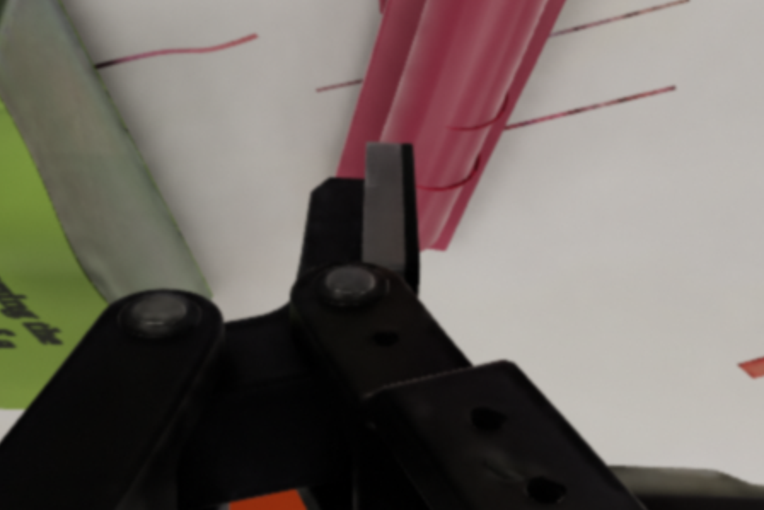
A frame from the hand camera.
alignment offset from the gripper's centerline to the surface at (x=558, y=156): 2.2 centimeters right; 7.2 centimeters down
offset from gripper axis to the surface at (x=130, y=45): 10.3 centimeters left; 3.1 centimeters down
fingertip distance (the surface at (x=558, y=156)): 19.3 centimeters
